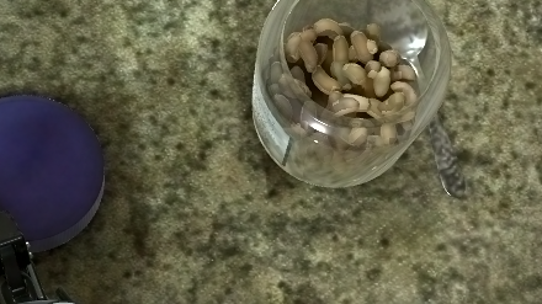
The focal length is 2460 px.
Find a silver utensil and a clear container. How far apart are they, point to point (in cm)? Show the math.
Silver utensil: pixel (444, 153), depth: about 177.2 cm
Clear container: pixel (360, 110), depth: about 172.2 cm
Gap across the image: about 7.2 cm
Depth gap = 177.2 - 172.2 = 5.0 cm
Distance = sqrt(gap across the image^2 + depth gap^2) = sqrt(7.2^2 + 5.0^2) = 8.8 cm
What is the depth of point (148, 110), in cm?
177.5
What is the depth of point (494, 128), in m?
1.787
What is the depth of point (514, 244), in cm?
176.1
